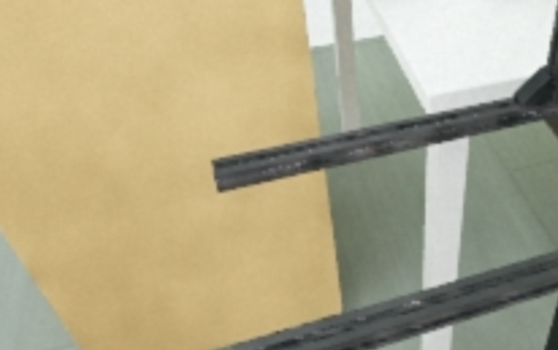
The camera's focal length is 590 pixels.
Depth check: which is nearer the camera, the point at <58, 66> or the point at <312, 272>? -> The point at <58, 66>.
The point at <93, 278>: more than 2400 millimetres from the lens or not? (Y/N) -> N.
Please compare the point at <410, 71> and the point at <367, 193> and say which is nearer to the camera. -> The point at <410, 71>.
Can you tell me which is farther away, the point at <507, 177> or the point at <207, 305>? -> The point at <507, 177>.
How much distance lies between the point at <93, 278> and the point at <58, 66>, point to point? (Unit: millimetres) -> 394 millimetres.
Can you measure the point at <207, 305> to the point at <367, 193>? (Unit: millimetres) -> 498 millimetres.
